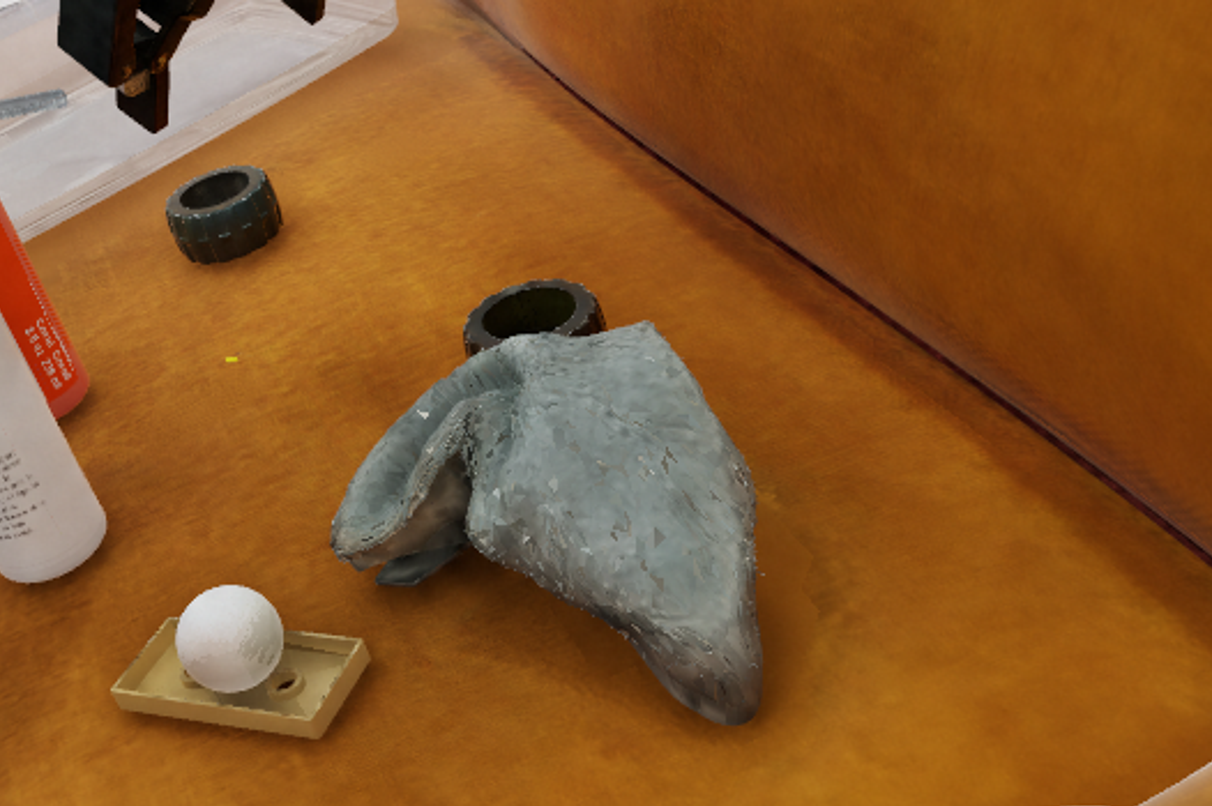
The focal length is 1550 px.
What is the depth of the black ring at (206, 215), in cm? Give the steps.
Physical size ~ 6.0 cm
Edges: (172, 235), (276, 194)
Apparent size = sqrt((276 - 172)**2 + (235 - 194)**2) = 112 px
Depth = focal length * physical size / apparent size = 1550 * 6.0 / 112 = 83.0 cm
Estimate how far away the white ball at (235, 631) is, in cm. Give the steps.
Physical size ~ 3.6 cm
Edges: (191, 676), (266, 601)
Apparent size = sqrt((266 - 191)**2 + (676 - 601)**2) = 106 px
Depth = focal length * physical size / apparent size = 1550 * 3.6 / 106 = 52.6 cm
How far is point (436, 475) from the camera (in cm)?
54.4
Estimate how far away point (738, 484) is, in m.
0.502
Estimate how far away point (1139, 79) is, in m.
0.435
